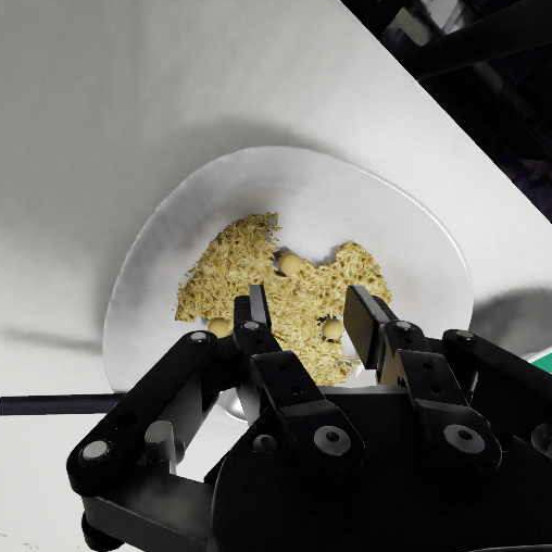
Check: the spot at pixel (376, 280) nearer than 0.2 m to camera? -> No
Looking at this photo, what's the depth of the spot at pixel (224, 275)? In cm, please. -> 22.6 cm
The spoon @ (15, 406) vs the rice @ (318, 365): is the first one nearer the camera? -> Yes
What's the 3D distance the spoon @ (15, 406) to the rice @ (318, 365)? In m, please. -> 0.192 m
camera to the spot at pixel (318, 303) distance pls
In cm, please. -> 24.0 cm
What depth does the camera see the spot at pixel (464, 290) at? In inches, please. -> 8.5 in
